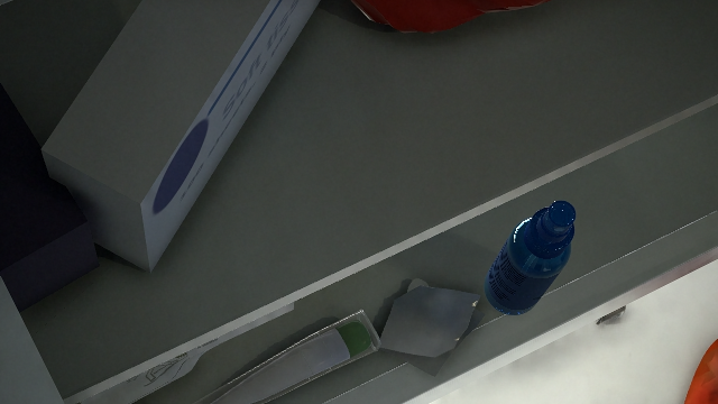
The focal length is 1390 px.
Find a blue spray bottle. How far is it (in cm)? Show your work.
Pixel: (507, 283)
Edges: (499, 253), (549, 286)
Size in the image = √((549 - 499)² + (286 - 253)²) = 60 px
True size ≈ 3.1 cm
Depth = focal length × true size / size in the image = 1390 × 3.1 / 60 = 71.8 cm
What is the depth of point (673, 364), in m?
1.327
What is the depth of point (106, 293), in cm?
48.9
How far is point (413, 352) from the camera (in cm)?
74.7
